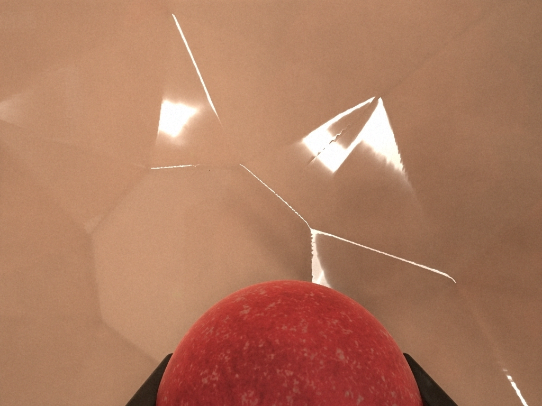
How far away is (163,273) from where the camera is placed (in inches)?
5.39

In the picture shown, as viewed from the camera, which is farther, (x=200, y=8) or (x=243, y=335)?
(x=200, y=8)

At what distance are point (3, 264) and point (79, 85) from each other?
64mm

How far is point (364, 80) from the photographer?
10.8cm

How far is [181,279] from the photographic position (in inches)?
5.42

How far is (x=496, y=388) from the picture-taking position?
0.114 m

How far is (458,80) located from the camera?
0.096 metres

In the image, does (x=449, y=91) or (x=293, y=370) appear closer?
(x=293, y=370)

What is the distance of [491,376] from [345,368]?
0.079m

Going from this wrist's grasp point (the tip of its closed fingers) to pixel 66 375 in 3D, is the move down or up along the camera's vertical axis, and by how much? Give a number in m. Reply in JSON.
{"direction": "down", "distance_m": 0.018}

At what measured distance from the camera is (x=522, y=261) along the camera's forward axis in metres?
0.107

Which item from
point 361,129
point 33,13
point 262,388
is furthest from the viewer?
point 361,129

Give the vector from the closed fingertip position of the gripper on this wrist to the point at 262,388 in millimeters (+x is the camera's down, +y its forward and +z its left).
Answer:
(-13, -36, 6)

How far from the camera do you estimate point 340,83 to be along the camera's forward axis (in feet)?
0.360

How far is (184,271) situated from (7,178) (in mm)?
63

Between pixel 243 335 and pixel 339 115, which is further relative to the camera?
pixel 339 115

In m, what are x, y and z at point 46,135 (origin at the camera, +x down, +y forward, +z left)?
(-0.021, 0.114, 0.068)

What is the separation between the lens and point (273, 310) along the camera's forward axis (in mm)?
72

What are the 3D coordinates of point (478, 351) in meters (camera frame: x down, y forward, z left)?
(0.046, 0.117, -0.064)

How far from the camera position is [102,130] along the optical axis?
118 millimetres

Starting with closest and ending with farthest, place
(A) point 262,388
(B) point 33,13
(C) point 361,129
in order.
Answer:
(A) point 262,388 → (B) point 33,13 → (C) point 361,129

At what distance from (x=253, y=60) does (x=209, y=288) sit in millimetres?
81

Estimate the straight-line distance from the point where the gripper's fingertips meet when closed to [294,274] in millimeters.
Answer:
47

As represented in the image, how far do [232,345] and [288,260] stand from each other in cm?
7.3

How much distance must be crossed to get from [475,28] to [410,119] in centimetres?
2.8

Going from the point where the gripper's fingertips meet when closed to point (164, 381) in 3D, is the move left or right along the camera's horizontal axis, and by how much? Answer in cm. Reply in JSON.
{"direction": "left", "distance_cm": 2.5}

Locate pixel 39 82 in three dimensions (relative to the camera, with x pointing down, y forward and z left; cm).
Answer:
(-3.4, 10.6, 6.5)
